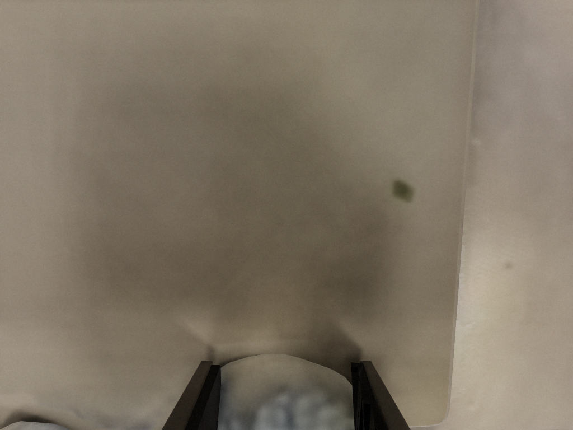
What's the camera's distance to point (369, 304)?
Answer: 4.5 inches
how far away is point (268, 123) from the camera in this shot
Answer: 4.0 inches
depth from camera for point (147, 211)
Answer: 4.2 inches
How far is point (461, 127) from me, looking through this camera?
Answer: 4.0 inches
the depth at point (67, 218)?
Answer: 4.3 inches
